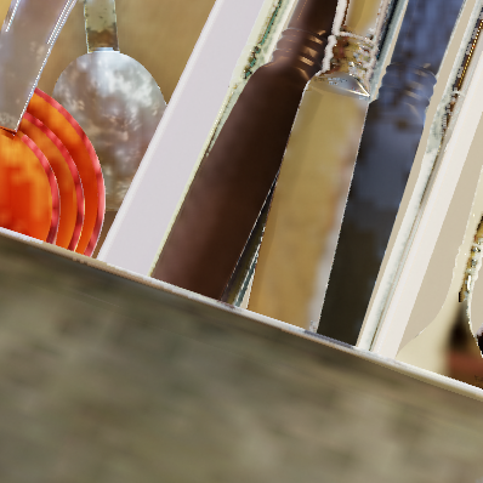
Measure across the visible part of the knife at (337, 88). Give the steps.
Real size ≈ 1.8 cm
Edge pixels: (308, 81), (370, 96)
Size in the image = √((370 - 308)² + (96 - 81)²) = 64 px
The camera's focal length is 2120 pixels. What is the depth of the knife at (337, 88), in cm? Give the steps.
Depth = focal length × real size / size in the image = 2120 × 1.8 / 64 = 59.6 cm
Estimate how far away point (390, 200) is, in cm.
57.1
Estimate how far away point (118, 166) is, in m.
0.597
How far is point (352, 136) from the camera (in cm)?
57.7
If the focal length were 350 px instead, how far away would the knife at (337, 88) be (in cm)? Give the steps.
Depth = focal length × real size / size in the image = 350 × 1.8 / 64 = 9.8 cm
